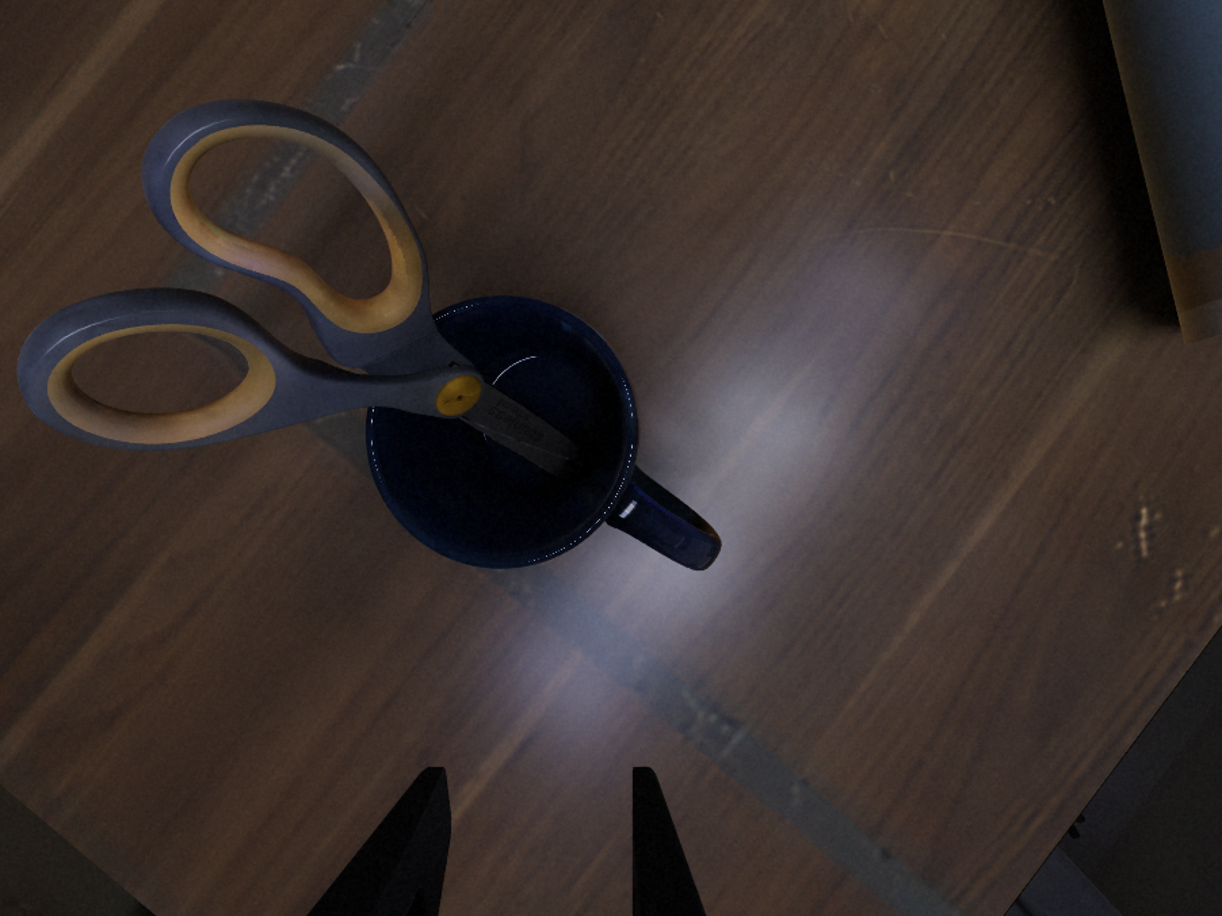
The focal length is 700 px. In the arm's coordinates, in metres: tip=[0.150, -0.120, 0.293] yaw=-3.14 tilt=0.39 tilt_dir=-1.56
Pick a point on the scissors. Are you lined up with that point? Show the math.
Scissors: at (394, 348)
Spot straight below the gripper: (599, 528)
Gap right in the image ~ -0.051 m
Gap up in the image ~ 0.075 m
Image right, in the arm's axes = (cos(yaw), sin(yaw)) = (cos(-3.14), sin(-3.14)) = (-1.000, -0.002)
Image up, in the arm's axes = (-sin(yaw), cos(yaw)) = (0.002, -1.000)
Move = gap right * image right + gap up * image up = -0.051 * (-1.000, -0.002) + 0.075 * (0.002, -1.000) = (0.051, -0.075) m
Target = tip + move = (0.150, -0.120) + (0.051, -0.075) = (0.201, -0.195) m
Length of the move = sqrt(0.051**2 + (-0.075)**2) = 0.091 m
Lined up (within 0.02 m)? 0.091 >= 0.02, so no
